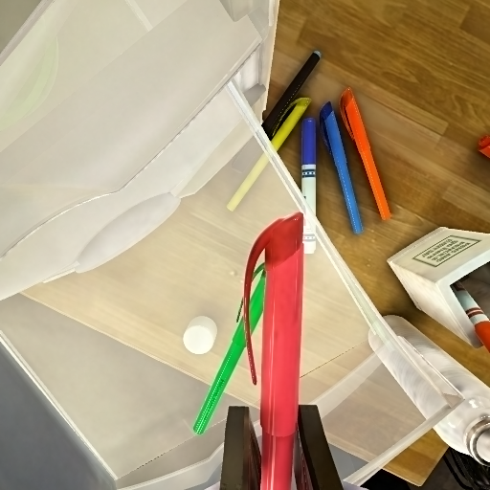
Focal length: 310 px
What's the sideways correction so the jaws line up with the green pen at pixel (233, 351)? (Unit: cm)
1.7 cm left
Quick one: gripper-relative move to the orange marker at pixel (380, 198), all three components?
A: 13.0 cm right, 8.1 cm up, 23.3 cm forward B: 13.0 cm right, 8.1 cm down, 23.3 cm forward C: 13.0 cm left, 8.1 cm up, 23.3 cm forward D: 13.0 cm left, 8.1 cm down, 23.3 cm forward
A
Exercise: find the lateral displacement from the fingertips to the blue marker at pixel (353, 209).
A: 10.3 cm right B: 10.3 cm left
A
need the TCP aimed at the blue marker at pixel (353, 209), camera frame up or down?
A: down B: up
B
If we only count the gripper's forward direction, how far is the blue marker at pixel (353, 209) from the fingertips?
A: 23.4 cm B: 6.2 cm C: 45.7 cm D: 12.0 cm
A
